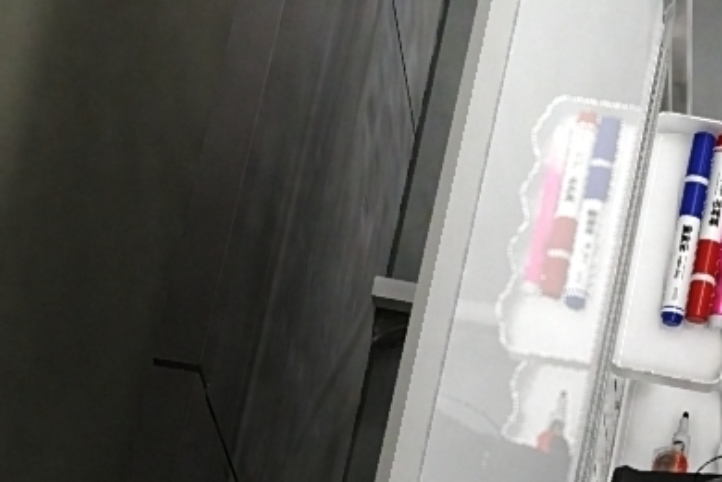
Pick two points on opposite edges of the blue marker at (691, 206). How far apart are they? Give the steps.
Real size ≈ 14.8 cm
Edge pixels: (670, 325), (705, 131)
Apparent size = √((705 - 670)² + (325 - 131)²) = 197 px
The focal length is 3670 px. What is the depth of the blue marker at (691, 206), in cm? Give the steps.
Depth = focal length · real size / apparent size = 3670 · 14.8 / 197 = 275.7 cm
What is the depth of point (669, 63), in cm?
260.4
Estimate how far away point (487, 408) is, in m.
1.772
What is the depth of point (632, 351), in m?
2.597
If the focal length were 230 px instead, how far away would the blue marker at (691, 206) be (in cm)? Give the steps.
Depth = focal length · real size / apparent size = 230 · 14.8 / 197 = 17.3 cm
